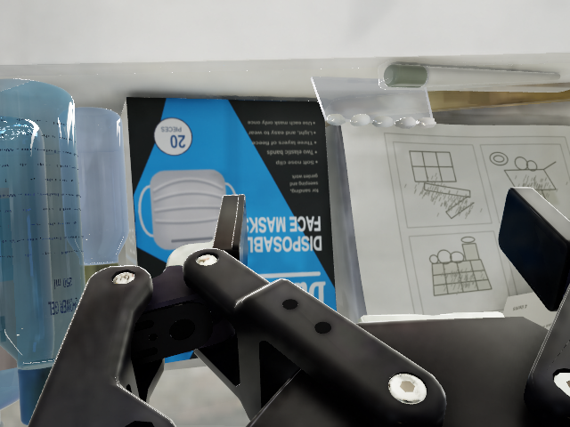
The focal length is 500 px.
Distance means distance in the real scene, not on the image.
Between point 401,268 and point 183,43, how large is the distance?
0.19m

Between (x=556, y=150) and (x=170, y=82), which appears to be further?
(x=556, y=150)

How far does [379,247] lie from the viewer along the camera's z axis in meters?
0.33

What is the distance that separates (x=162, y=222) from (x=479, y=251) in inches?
8.17

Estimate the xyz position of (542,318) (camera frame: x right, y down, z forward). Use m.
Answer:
(0.165, 0.067, 0.324)

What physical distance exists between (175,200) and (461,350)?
23.4 cm

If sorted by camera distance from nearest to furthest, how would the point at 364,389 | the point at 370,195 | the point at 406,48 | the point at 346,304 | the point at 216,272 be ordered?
the point at 364,389
the point at 216,272
the point at 406,48
the point at 370,195
the point at 346,304

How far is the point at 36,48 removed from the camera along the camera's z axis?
0.761 feet

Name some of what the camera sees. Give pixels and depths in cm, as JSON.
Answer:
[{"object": "blue bottle", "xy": [12, 230], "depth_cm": 24.7}, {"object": "thermometer", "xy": [392, 76], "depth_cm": 26.1}]

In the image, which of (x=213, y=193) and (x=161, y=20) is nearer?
(x=161, y=20)

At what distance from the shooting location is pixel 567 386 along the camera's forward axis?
0.08m

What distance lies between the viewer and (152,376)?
0.12m

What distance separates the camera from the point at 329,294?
0.34 metres

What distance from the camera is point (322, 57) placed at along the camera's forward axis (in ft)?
0.83

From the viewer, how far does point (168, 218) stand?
301mm

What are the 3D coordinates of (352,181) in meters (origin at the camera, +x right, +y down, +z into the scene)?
(0.044, -0.021, 0.331)

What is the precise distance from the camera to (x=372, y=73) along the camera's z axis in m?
0.29

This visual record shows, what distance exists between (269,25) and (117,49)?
75mm
